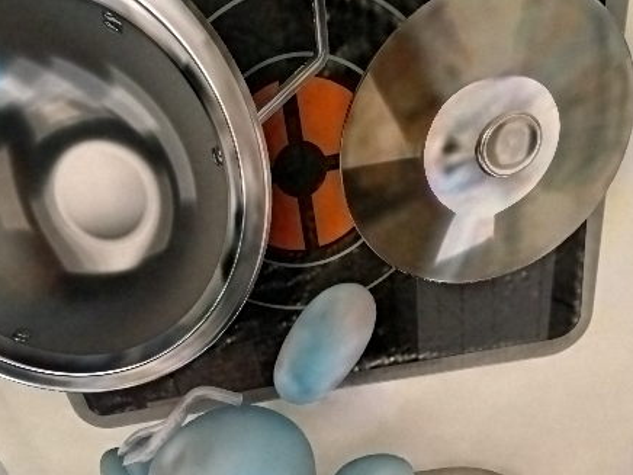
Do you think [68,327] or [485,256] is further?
[485,256]

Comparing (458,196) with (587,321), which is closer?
(458,196)

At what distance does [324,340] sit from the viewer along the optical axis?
2.56 inches

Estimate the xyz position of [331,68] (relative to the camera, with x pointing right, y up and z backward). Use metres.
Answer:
(0.001, 0.045, -0.104)

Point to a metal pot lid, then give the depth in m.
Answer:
(479,192), 0.112 m

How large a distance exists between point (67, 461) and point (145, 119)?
143 millimetres

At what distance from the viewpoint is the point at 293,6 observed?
0.099m

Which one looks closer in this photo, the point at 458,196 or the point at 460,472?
the point at 458,196

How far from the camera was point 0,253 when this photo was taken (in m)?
0.080

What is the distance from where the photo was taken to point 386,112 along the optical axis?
105 mm

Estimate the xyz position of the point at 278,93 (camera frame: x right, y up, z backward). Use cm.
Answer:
(-1.0, 2.8, -7.3)

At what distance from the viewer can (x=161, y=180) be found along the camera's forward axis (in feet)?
0.314

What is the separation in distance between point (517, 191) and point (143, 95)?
0.109 meters

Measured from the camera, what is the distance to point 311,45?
102 millimetres

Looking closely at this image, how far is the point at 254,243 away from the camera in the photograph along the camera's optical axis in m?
0.075

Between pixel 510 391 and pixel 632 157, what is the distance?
0.086m

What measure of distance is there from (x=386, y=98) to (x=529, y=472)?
0.533 ft

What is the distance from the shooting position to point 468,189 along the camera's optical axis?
0.366 feet
